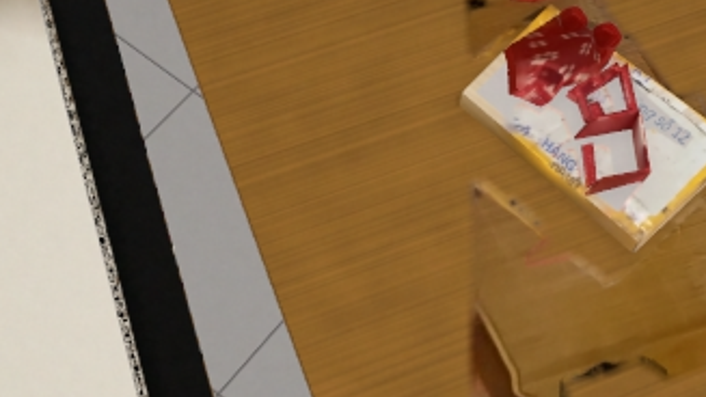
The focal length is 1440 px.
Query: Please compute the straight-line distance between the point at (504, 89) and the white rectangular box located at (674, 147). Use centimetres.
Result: 30 cm.
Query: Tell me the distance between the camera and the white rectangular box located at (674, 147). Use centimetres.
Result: 235 cm.
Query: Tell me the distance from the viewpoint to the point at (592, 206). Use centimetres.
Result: 230 cm.
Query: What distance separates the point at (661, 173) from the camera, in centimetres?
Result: 233 cm.
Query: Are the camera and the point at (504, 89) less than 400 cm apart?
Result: Yes.
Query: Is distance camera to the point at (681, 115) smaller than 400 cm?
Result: Yes.
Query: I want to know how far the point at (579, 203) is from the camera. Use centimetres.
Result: 233 cm.
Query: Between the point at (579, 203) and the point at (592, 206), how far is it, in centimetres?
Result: 3 cm.
